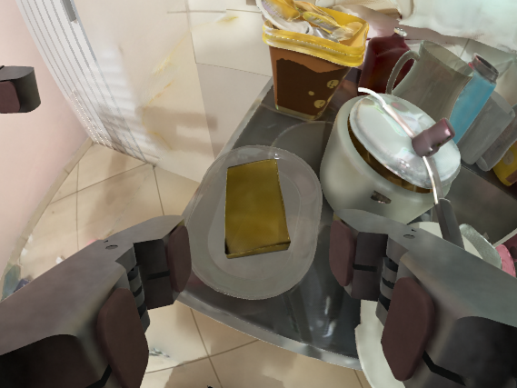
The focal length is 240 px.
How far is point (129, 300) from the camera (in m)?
0.059
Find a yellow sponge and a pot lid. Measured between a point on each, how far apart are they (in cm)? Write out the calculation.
Yellow sponge: at (258, 212), depth ≈ 29.2 cm
Pot lid: at (397, 125), depth ≈ 23.4 cm
Difference in the image plane ≈ 18.5 cm
Depth difference = 29.2 - 23.4 = 5.8 cm
Total distance = √(difference in the image plane² + depth difference²) = √(18.5² + 5.8²) = 19.4 cm
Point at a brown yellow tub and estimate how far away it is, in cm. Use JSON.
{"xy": [306, 80], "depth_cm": 34.0}
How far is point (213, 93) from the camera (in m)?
0.719
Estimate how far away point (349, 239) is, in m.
0.101
